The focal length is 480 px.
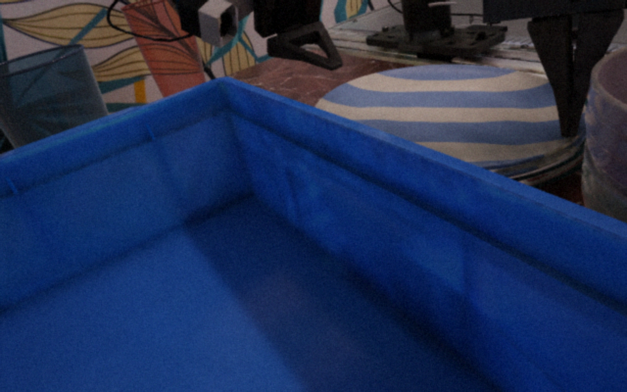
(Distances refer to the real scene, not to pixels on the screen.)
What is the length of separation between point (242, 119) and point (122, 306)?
153mm

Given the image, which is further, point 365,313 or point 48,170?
point 48,170

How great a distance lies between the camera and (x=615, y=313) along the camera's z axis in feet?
0.457

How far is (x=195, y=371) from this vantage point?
0.249 meters

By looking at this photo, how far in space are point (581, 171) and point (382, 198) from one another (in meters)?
0.191

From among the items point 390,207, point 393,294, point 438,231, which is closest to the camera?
point 438,231

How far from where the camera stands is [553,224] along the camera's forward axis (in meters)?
0.149

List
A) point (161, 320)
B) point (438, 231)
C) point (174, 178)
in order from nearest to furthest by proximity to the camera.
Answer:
point (438, 231)
point (161, 320)
point (174, 178)

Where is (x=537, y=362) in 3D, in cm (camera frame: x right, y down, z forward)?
(8.3, 6.2, 17.8)

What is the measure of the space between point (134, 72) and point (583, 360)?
74.7 cm

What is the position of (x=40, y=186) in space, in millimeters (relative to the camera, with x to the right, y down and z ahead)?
(-186, -6, 325)

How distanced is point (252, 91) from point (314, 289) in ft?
0.454

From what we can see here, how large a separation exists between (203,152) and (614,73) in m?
0.275

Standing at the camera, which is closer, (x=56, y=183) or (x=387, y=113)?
(x=56, y=183)

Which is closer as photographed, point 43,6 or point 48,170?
point 48,170

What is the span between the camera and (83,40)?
0.700m

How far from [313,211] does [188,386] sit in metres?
0.125

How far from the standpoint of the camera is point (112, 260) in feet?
1.188

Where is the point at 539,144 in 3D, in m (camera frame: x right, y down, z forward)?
(0.149, -0.034, 0.314)

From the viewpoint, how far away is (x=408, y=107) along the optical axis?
0.395 metres

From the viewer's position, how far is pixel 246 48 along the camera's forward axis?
0.849m

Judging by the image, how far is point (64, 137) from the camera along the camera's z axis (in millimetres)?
327

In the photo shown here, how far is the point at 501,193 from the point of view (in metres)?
0.162
